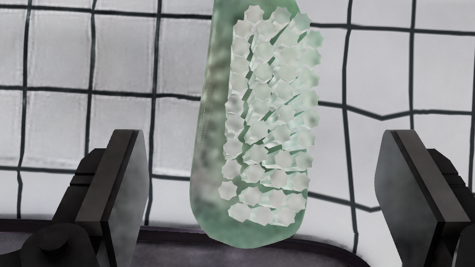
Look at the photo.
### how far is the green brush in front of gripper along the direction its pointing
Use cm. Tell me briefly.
Approx. 1.8 centimeters.

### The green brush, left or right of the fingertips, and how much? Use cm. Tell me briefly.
0.4 centimeters to the left, approximately.

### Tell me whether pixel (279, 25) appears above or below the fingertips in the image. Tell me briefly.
In the image, pixel (279, 25) is above the fingertips.

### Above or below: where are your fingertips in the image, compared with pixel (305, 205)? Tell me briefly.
The fingertips appear above pixel (305, 205) in the image.

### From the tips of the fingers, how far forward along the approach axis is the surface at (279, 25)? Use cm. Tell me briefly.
1.7 centimeters in the pointing direction.

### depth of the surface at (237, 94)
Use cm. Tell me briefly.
That's 12.6 centimeters.

